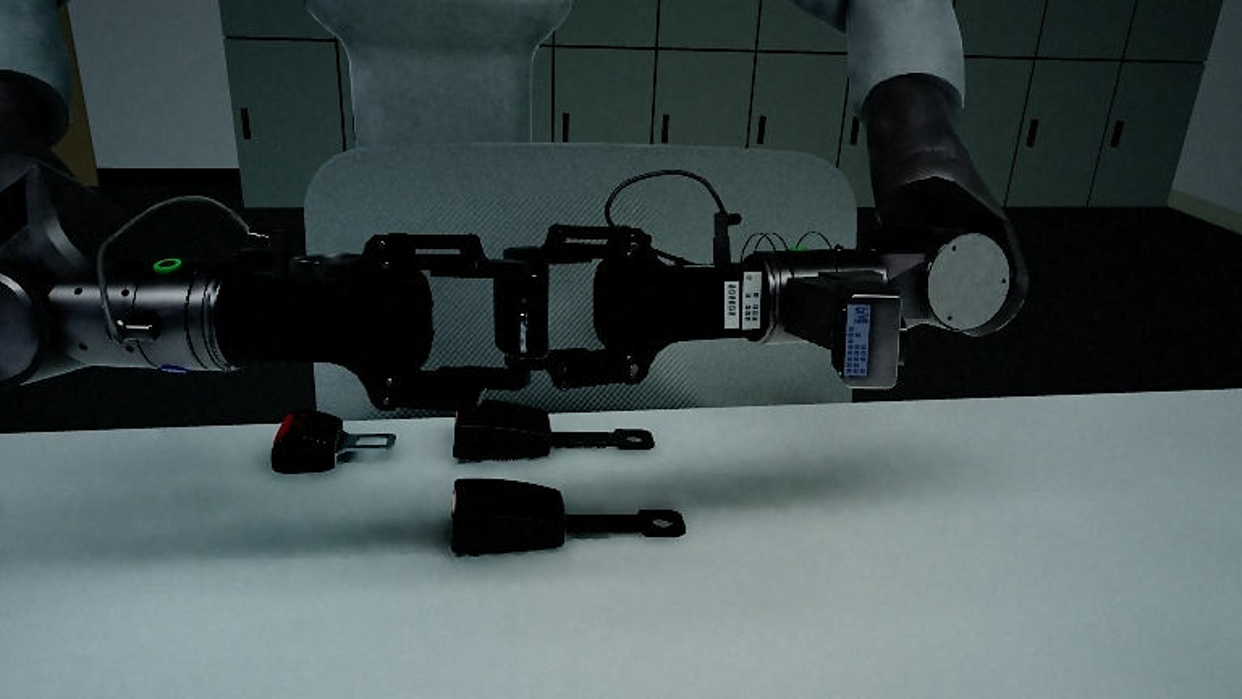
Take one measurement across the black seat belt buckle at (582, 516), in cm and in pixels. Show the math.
True span: about 16.0 cm
Opposite edges: (452, 516), (682, 516)
Span in pixels = 682 - 452 = 230 px
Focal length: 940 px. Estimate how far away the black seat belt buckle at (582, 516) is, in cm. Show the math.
Distance = focal length * true span / span in pixels = 940 * 16.0 / 230 = 65.4 cm
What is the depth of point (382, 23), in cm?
88.0
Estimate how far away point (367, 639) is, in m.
0.53
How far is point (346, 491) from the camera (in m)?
0.67
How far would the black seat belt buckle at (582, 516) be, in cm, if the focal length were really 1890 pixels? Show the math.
Distance = focal length * true span / span in pixels = 1890 * 16.0 / 230 = 131.5 cm
